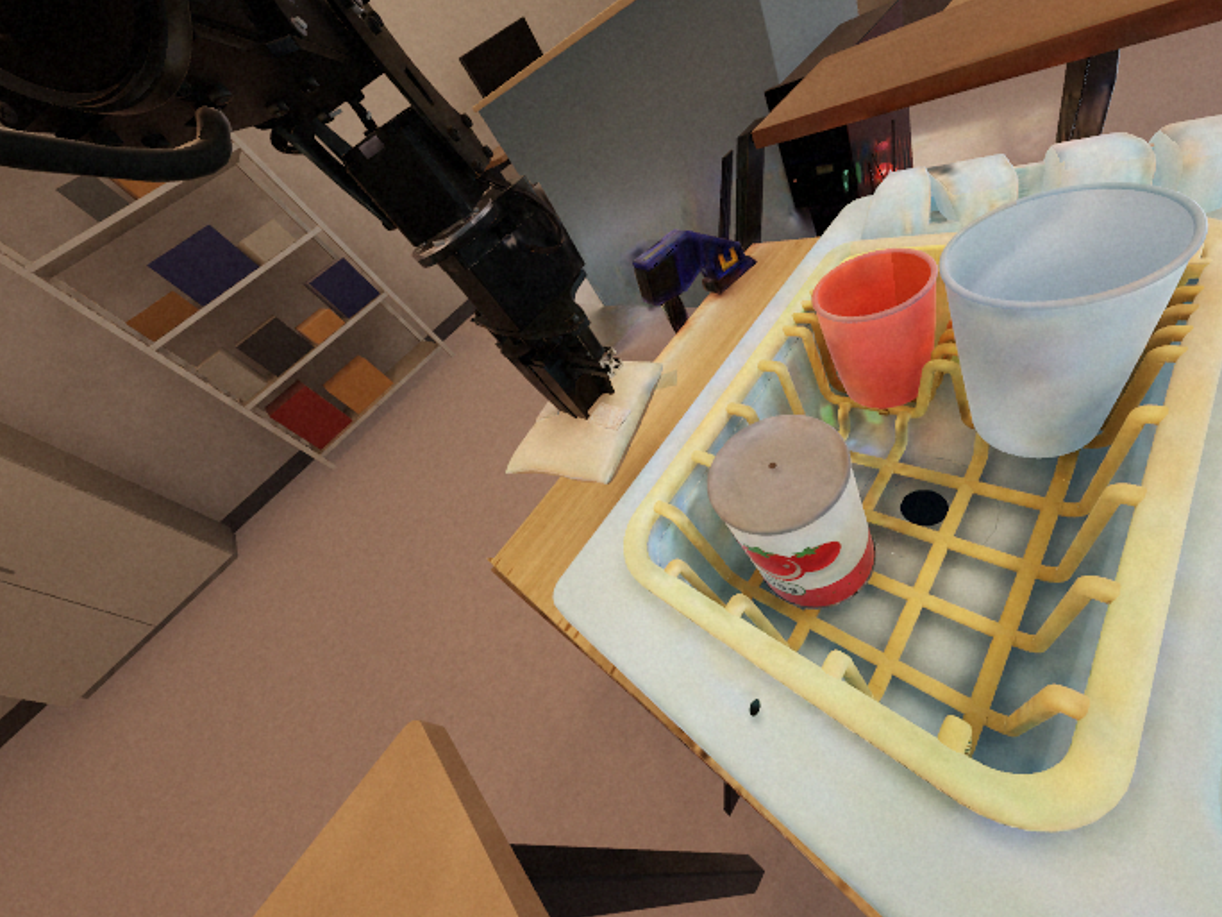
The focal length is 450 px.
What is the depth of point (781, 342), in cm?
19.5
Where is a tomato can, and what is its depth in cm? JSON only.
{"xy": [769, 485], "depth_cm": 13.5}
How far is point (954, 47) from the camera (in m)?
0.334
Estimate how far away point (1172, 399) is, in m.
0.109
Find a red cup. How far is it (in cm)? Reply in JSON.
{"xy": [858, 324], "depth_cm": 15.8}
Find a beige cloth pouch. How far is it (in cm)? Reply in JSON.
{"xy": [572, 447], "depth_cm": 23.3}
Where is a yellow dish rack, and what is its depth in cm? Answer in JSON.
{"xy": [1124, 626], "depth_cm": 8.7}
